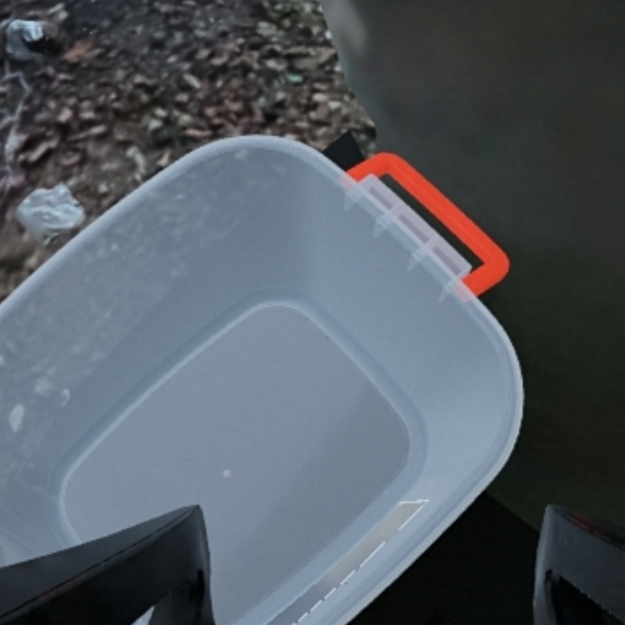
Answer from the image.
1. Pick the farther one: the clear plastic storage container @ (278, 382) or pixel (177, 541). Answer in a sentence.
In this photo, of the clear plastic storage container @ (278, 382) and pixel (177, 541), the more distant one is the clear plastic storage container @ (278, 382).
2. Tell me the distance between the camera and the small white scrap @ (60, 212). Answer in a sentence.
The small white scrap @ (60, 212) is at a depth of 1430 mm.
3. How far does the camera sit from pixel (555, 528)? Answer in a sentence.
The depth of pixel (555, 528) is 78 mm.
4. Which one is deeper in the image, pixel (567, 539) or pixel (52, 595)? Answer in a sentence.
Ranking pixel (52, 595) and pixel (567, 539) by depth, the farther comes out as pixel (567, 539).
